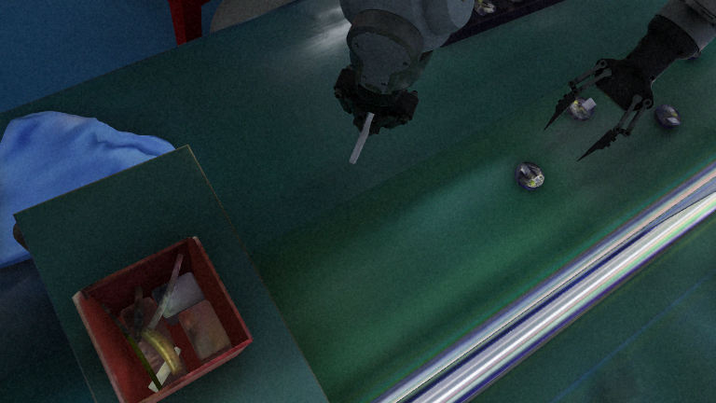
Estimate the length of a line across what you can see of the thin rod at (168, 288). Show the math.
True span ≈ 7.3 cm
Edges: (151, 329), (183, 254)
Span in the image = √((183 - 151)² + (329 - 254)²) = 82 px
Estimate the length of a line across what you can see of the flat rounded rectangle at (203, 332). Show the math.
True span ≈ 3.0 cm
Edges: (189, 340), (220, 323)
Span in the image = √((220 - 189)² + (340 - 323)²) = 35 px
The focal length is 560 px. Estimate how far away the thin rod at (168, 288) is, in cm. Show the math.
Depth = focal length · true span / span in the image = 560 · 7.3 / 82 = 49.9 cm
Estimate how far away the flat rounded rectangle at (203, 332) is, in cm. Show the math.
Depth = focal length · true span / span in the image = 560 · 3.0 / 35 = 48.0 cm
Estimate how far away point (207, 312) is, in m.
0.498
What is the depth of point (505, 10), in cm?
90.1
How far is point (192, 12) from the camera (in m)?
1.544
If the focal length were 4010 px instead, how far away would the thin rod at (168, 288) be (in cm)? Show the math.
Depth = focal length · true span / span in the image = 4010 · 7.3 / 82 = 357.0 cm
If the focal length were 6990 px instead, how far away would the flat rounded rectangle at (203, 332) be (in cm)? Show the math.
Depth = focal length · true span / span in the image = 6990 · 3.0 / 35 = 599.1 cm
